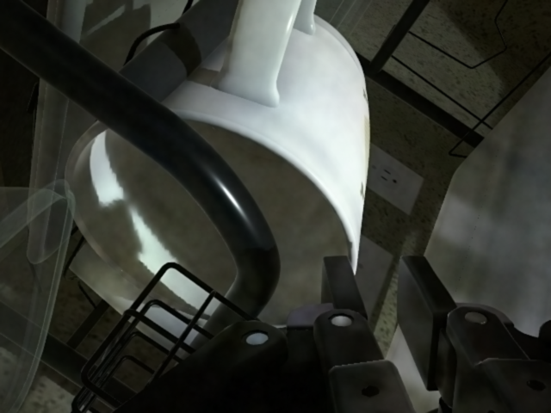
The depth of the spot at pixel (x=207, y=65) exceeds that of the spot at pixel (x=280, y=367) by 2.6 in.
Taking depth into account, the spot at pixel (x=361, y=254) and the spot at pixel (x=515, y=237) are 8.8 in apart.
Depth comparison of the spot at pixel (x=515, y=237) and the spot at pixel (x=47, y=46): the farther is the spot at pixel (x=515, y=237).
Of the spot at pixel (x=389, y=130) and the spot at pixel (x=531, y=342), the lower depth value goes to the spot at pixel (x=531, y=342).
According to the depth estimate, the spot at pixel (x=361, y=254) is 21.2 in from the camera.
